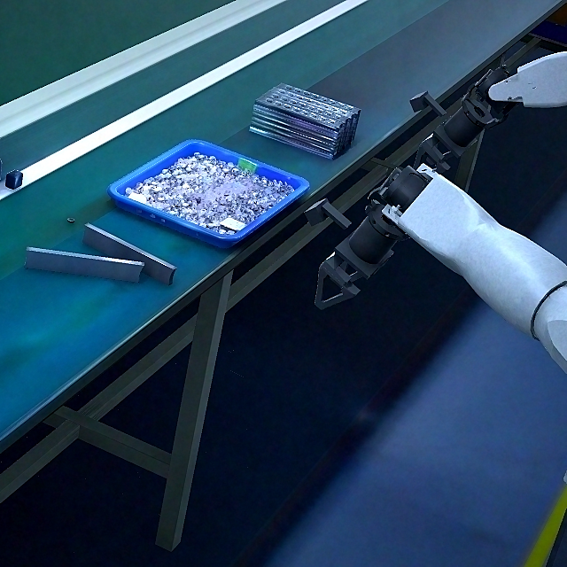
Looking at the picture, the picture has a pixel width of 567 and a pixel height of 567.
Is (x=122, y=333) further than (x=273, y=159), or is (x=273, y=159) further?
(x=273, y=159)

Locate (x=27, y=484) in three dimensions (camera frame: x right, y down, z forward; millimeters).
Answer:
(-551, 433, 3055)

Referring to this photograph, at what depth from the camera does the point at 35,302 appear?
86.25 inches

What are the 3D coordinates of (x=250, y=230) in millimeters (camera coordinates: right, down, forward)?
(-58, -92, 2473)

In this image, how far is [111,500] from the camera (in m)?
3.058

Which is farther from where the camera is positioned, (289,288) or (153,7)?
(289,288)

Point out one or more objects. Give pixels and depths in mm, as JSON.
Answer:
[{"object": "blue plastic tray", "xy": [220, 241], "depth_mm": 2451}, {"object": "grey slotted plate", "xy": [152, 263], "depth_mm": 2315}]

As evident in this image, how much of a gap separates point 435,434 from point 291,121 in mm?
1012

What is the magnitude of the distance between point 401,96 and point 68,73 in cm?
77.9

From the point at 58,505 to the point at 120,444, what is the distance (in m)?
0.232

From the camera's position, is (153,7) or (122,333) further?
(153,7)

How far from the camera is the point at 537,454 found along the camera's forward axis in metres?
3.533

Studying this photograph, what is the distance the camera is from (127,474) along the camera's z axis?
10.334 ft

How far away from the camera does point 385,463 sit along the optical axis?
11.066ft

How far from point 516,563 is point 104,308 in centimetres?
134.7

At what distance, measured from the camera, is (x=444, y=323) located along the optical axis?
4028mm

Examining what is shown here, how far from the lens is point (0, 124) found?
2.730m

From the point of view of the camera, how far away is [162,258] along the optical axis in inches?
94.16
